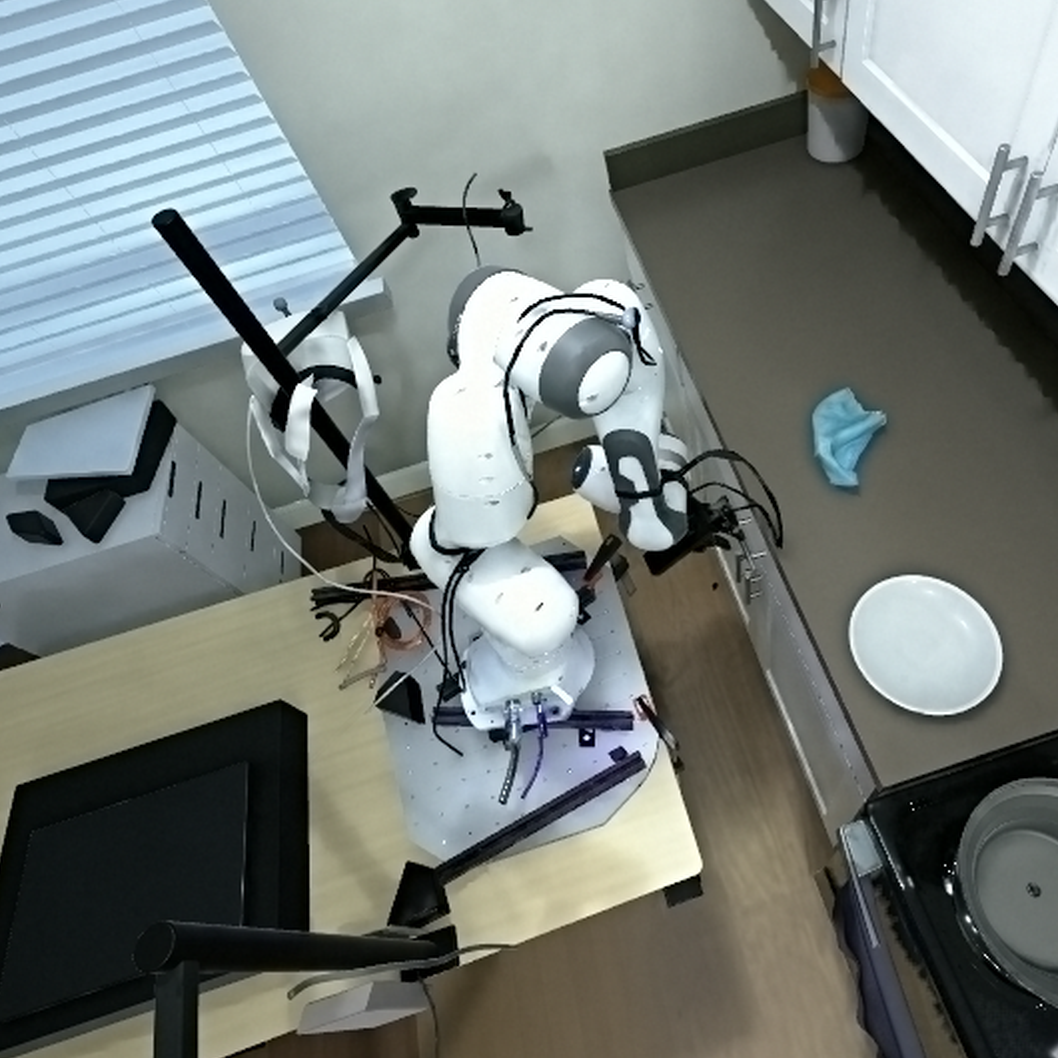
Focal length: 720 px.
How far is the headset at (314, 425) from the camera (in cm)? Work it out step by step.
Actual size ≈ 16.2 cm
Opposite edges: (265, 443), (377, 404)
Size in pixels = √((377 - 265)² + (443 - 404)²) = 119 px
Distance from the camera = focal length × actual size / size in pixels = 720 × 16.2 / 119 = 98.0 cm
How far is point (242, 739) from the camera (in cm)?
114.7
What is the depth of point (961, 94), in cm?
86.2
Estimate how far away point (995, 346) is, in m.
1.33
